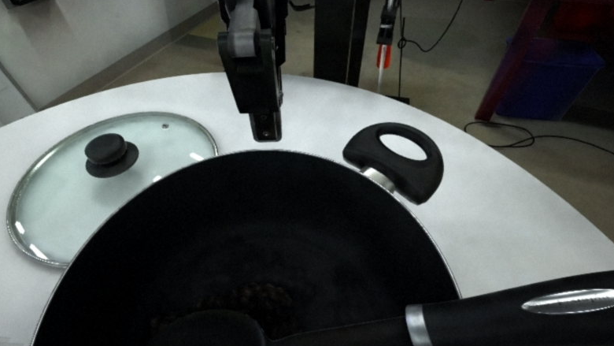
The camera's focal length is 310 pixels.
* **which nearer pixel (50, 47) or pixel (362, 63):** pixel (50, 47)
* **pixel (334, 155) or pixel (354, 249) nearer camera:** pixel (354, 249)
* **distance camera to pixel (116, 91):** 51 centimetres
* **pixel (220, 296) z distance from camera:** 28 centimetres
* **estimated depth of pixel (302, 309):** 28 centimetres
* **Distance (pixel (354, 249), pixel (116, 91)):** 48 centimetres
